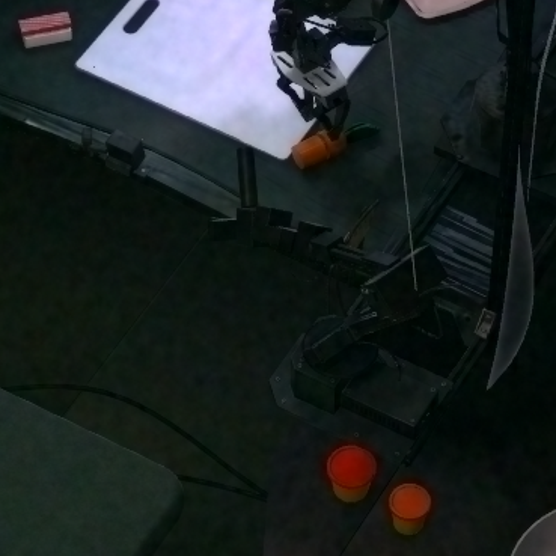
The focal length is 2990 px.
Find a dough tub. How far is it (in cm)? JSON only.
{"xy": [415, 511], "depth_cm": 407.4}
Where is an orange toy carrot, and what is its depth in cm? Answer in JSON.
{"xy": [333, 146], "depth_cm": 431.2}
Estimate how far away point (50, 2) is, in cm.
451.8
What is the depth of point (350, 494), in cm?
411.9
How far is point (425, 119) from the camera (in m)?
4.398
